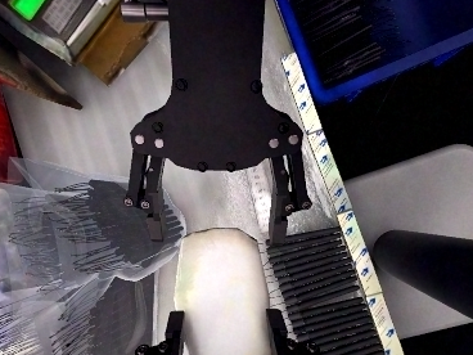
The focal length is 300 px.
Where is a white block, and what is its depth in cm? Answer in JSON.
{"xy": [214, 263], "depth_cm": 20.1}
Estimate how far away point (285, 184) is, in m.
0.174
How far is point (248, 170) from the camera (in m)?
0.439
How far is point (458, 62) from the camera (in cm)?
105.9
